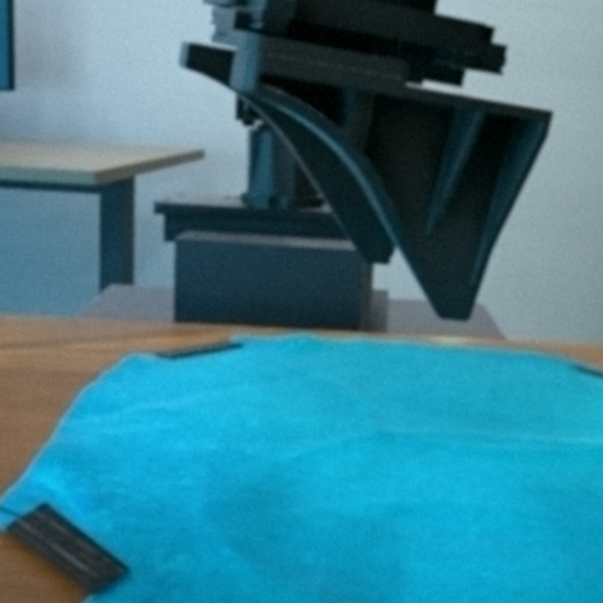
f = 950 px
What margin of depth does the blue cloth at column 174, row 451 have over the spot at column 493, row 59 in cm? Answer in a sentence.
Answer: The difference in camera distance, the blue cloth at column 174, row 451 minus the spot at column 493, row 59, is 7 centimeters.
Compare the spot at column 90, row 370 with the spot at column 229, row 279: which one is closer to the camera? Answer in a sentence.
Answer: In the comparison between the spot at column 90, row 370 and the spot at column 229, row 279, the closer to the camera is the spot at column 90, row 370.
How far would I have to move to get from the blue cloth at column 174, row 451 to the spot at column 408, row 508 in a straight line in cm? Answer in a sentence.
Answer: From the blue cloth at column 174, row 451 to the spot at column 408, row 508 it is 10 centimeters.
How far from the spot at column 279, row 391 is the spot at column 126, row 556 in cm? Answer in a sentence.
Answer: Taking depth into account, the spot at column 126, row 556 and the spot at column 279, row 391 are 18 centimeters apart.
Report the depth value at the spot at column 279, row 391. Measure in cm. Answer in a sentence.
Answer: Along the camera's viewing axis, the spot at column 279, row 391 is 47 centimeters out.
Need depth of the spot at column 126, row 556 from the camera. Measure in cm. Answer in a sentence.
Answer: Measured from the camera, the spot at column 126, row 556 is 30 centimeters away.
